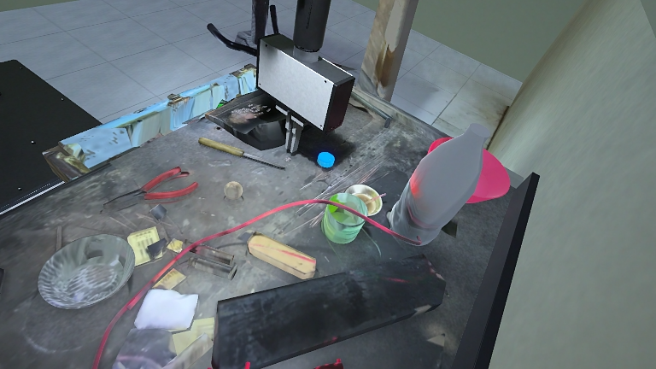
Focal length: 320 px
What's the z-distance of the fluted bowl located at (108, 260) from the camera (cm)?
39.0 cm.
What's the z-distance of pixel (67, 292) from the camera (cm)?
35.7 cm.
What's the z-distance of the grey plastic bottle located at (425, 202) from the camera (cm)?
43.4 cm.
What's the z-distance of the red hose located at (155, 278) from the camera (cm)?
38.6 cm.
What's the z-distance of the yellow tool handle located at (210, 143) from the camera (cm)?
54.8 cm.
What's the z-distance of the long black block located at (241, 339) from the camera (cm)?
34.6 cm.
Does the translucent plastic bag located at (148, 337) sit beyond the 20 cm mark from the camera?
Yes.
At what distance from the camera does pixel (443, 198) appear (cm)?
41.5 cm.
